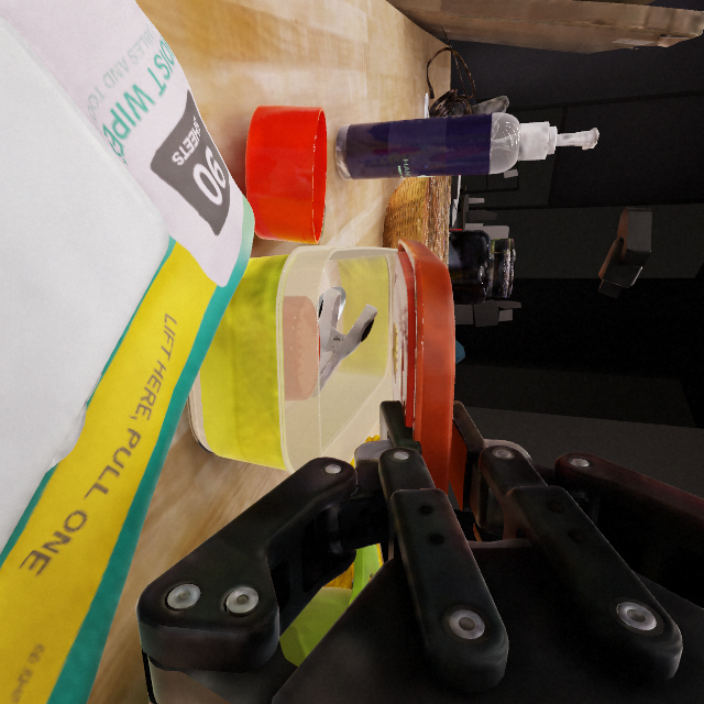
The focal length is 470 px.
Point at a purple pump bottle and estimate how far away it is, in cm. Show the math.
Location: (464, 147)
Endpoints: (335, 153), (598, 136)
Apparent size = √((598 − 335)² + (153 − 136)²) = 264 px
True size ≈ 21.2 cm
Distance from the camera = focal length × true size / apparent size = 470 × 21.2 / 264 = 37.7 cm
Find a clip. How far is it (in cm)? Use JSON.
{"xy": [340, 350], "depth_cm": 35.6}
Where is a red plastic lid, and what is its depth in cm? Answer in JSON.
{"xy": [411, 319], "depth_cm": 14.5}
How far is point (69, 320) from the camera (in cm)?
10.1
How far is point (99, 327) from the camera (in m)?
0.108
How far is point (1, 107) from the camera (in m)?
0.087
